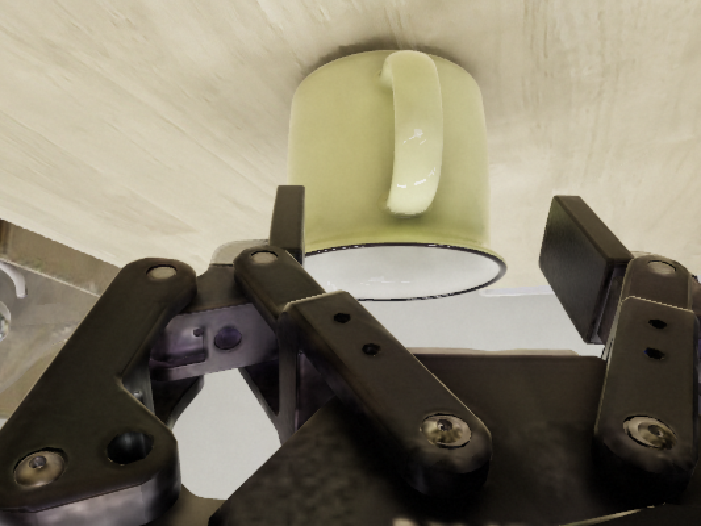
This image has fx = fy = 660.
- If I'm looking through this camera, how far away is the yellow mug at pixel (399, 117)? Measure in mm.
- 212mm.
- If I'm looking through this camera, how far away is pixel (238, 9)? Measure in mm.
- 242mm.
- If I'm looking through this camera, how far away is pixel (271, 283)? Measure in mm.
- 117mm.
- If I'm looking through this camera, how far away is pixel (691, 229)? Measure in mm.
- 494mm.
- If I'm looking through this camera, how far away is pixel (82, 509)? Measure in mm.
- 76mm.
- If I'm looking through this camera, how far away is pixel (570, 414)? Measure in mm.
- 94mm.
